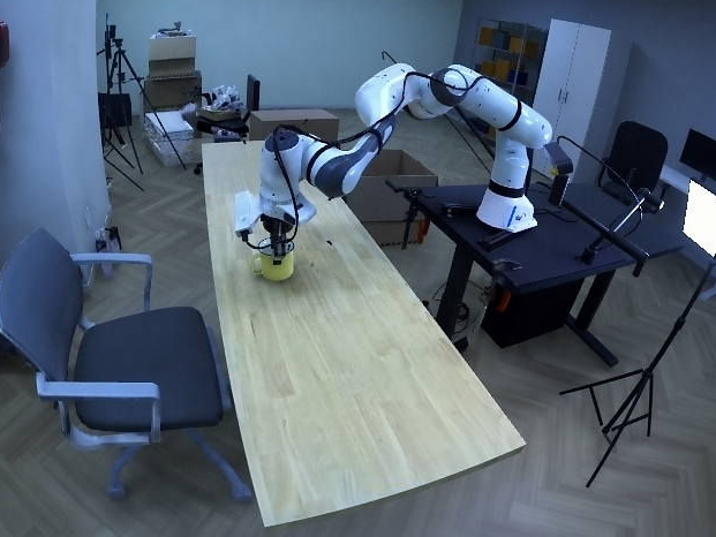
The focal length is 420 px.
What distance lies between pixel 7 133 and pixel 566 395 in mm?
2871

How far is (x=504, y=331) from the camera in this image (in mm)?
1946

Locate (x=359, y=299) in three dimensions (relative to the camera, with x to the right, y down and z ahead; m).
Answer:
(0.003, 0.079, 1.073)

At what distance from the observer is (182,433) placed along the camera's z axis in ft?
4.54

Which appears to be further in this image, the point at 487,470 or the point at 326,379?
the point at 487,470

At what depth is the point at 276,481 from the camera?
62.4cm

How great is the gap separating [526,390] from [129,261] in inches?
67.09

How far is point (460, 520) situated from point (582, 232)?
1139 mm

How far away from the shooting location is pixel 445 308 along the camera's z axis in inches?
60.02

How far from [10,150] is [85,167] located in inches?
24.16

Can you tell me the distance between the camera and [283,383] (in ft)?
2.65

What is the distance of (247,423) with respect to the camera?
71.5 centimetres

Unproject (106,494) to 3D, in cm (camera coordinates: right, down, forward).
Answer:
(-85.6, 77.4, 110.1)

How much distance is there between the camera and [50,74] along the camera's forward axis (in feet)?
4.33

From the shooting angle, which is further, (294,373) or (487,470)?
(487,470)

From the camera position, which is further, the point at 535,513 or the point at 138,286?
the point at 138,286

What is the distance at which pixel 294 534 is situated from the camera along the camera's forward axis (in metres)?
1.13
